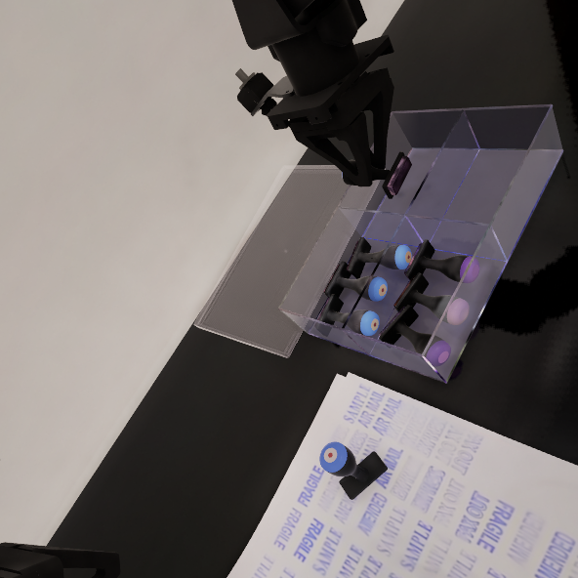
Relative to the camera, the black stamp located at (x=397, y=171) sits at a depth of 48.6 centimetres.
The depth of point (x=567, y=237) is 45.1 centimetres.
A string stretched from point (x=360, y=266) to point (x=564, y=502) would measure 27.0 centimetres.
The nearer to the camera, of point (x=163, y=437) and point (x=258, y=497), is point (x=258, y=497).
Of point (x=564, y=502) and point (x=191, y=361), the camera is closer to point (x=564, y=502).
